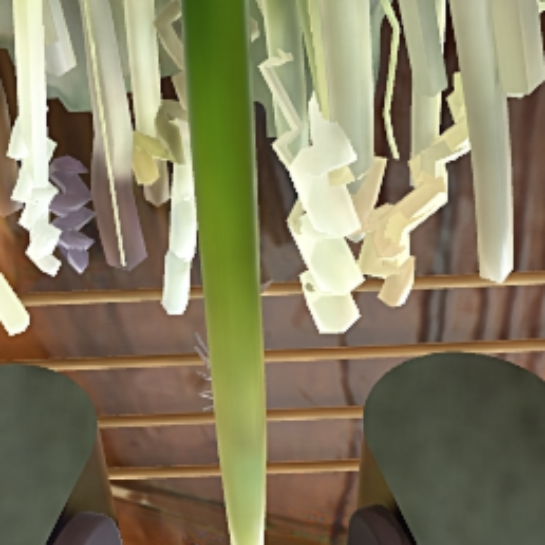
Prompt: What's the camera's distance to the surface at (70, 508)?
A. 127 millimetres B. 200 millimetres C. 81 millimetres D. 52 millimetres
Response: C

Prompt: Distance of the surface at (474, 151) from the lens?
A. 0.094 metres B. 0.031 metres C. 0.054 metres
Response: A

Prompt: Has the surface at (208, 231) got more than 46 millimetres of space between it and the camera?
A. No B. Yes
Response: B

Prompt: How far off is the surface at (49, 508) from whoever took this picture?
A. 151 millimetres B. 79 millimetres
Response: B

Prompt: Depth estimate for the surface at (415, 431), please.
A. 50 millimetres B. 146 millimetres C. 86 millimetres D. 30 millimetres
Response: C

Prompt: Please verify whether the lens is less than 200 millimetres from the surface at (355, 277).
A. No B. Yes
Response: B

